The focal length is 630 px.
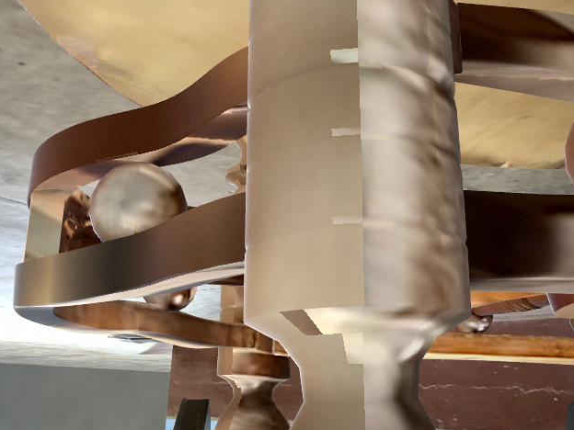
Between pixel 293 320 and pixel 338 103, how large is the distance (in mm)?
55

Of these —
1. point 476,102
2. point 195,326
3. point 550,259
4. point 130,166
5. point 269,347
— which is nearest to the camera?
point 550,259

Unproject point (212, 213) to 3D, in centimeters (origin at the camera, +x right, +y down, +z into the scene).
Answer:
(-2.5, 0.0, 21.6)

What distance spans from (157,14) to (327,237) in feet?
1.374

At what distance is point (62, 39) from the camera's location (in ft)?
1.815

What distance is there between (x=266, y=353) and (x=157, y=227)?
37.9 centimetres

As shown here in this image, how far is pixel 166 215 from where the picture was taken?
11.14 inches

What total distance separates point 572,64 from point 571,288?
7.6 cm

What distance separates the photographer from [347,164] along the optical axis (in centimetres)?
15.4

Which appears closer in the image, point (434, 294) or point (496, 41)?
point (434, 294)

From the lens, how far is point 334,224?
0.151 metres

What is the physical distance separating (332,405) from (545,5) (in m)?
0.446

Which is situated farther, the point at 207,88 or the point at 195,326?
the point at 195,326

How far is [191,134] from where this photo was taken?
267 millimetres

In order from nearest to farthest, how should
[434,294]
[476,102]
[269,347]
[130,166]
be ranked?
[434,294]
[130,166]
[269,347]
[476,102]

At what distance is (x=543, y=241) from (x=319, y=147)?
0.278 ft

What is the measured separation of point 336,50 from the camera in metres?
0.164

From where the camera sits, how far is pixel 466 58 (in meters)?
0.213

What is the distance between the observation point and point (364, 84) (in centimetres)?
16.0

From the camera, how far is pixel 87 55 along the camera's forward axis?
1.898ft

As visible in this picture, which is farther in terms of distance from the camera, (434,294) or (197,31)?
(197,31)

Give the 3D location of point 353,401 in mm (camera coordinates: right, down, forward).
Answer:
(16, 46, 155)

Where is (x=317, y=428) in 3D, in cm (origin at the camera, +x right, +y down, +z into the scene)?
(0.7, 5.2, 15.3)
